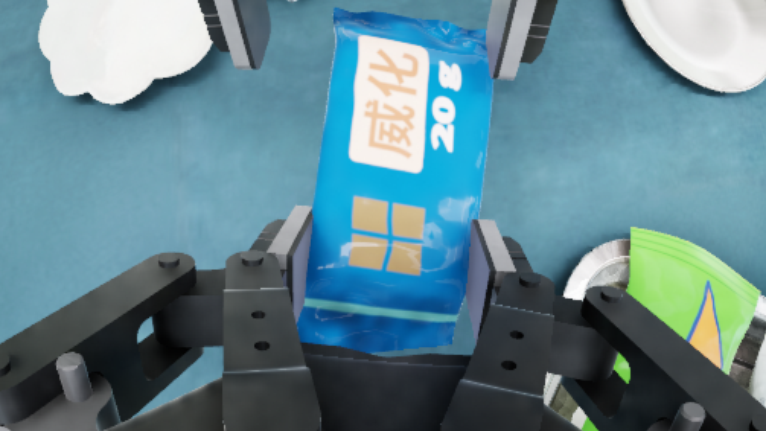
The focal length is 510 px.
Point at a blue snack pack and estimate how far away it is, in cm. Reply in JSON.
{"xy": [376, 226], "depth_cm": 14.2}
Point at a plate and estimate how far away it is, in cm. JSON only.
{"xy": [698, 28], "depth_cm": 29.0}
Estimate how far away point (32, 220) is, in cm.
27.5
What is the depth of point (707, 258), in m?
0.227
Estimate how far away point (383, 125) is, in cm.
15.1
